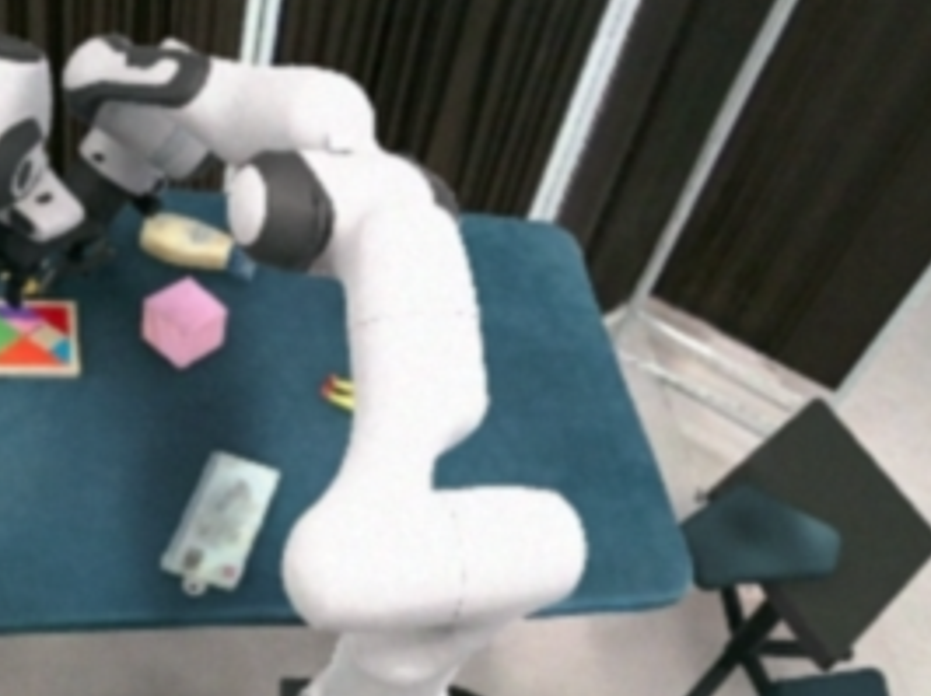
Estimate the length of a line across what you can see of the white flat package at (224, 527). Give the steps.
Physical span ≈ 8.9 cm
Edge pixels: (185, 509), (254, 542)
Span in pixels = √((254 - 185)² + (542 - 509)²) = 76 px
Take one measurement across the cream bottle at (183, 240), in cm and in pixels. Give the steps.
Physical span ≈ 11.3 cm
Edge pixels: (142, 230), (227, 252)
Span in pixels = √((227 - 142)² + (252 - 230)²) = 88 px
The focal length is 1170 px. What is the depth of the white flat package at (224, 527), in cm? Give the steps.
Distance from the camera = focal length · physical span / span in pixels = 1170 · 8.9 / 76 = 137.0 cm
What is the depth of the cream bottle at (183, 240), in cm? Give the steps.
Distance from the camera = focal length · physical span / span in pixels = 1170 · 11.3 / 88 = 150.2 cm
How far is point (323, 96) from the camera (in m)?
1.048
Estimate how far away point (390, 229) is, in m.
0.950
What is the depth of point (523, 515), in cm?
95.4
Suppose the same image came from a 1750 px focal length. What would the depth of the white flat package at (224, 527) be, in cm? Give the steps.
Distance from the camera = focal length · physical span / span in pixels = 1750 · 8.9 / 76 = 204.9 cm
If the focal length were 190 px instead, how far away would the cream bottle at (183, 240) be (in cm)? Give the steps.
Distance from the camera = focal length · physical span / span in pixels = 190 · 11.3 / 88 = 24.4 cm
